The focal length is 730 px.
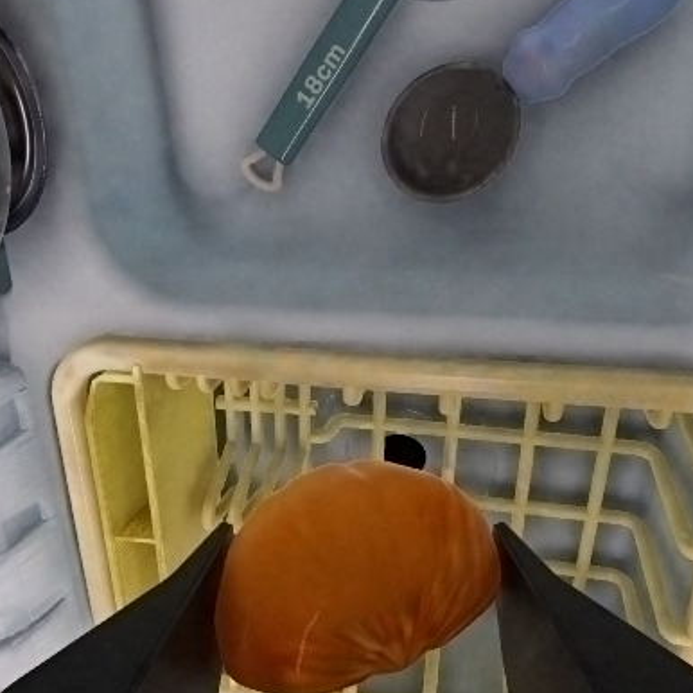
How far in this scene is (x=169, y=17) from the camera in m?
0.22

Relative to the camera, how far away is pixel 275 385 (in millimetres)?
192

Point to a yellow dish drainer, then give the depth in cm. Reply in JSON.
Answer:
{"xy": [144, 501], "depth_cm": 23.1}

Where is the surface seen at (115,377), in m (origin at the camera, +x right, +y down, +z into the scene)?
(-0.060, 0.008, 0.192)

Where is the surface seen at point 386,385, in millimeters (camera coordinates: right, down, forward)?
(10, 10, 179)

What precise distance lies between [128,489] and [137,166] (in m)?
0.10

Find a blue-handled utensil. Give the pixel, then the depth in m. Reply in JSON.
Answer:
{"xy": [449, 153], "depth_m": 0.219}

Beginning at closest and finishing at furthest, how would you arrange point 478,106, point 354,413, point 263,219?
point 478,106 < point 263,219 < point 354,413

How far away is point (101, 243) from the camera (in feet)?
0.63

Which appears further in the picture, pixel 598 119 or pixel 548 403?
pixel 598 119

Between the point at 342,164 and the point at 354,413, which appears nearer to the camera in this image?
the point at 342,164

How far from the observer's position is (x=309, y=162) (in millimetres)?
230

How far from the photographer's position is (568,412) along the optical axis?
0.790 feet

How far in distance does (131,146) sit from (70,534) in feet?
0.39

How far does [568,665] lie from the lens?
0.375 feet

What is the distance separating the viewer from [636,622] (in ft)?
0.77

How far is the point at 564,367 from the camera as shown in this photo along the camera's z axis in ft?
0.57

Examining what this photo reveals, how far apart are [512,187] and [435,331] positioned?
0.07 m
